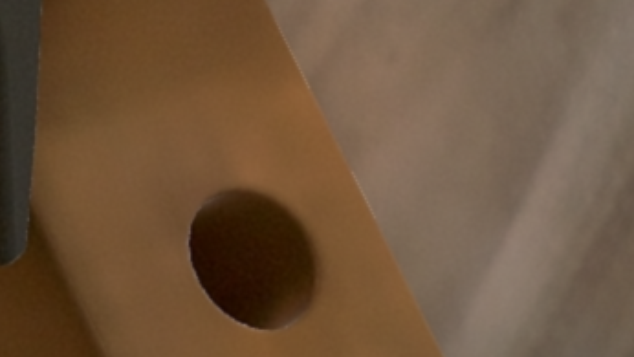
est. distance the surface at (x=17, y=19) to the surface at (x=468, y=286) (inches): 6
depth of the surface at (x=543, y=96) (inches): 29
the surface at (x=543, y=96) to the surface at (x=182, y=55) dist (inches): 4
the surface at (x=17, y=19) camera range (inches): 24
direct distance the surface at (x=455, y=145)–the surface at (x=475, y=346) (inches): 1
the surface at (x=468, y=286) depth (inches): 28
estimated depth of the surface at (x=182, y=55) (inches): 26
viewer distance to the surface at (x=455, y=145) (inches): 29
